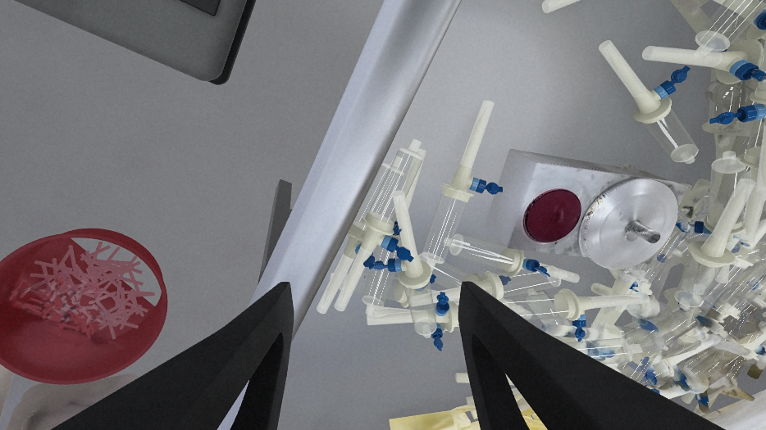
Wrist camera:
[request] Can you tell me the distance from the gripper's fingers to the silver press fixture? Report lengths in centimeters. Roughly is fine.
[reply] 14 cm.
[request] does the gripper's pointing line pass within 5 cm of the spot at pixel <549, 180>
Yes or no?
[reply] No.
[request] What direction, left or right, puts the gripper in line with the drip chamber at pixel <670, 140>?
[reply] Right.
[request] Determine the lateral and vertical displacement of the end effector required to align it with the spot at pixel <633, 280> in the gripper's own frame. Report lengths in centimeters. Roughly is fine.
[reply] 16 cm right, 7 cm down.
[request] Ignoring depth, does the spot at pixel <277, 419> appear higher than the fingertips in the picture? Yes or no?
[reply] No.
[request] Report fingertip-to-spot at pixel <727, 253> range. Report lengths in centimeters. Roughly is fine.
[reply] 23 cm.
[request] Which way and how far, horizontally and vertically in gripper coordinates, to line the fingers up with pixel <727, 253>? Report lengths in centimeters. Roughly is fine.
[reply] 20 cm right, 5 cm down.
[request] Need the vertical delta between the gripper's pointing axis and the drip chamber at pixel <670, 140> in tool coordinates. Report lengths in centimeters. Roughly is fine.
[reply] 1 cm up.
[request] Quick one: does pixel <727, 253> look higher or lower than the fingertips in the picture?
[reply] Higher.
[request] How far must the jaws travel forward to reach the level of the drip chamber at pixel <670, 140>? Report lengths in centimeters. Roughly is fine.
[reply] 12 cm.
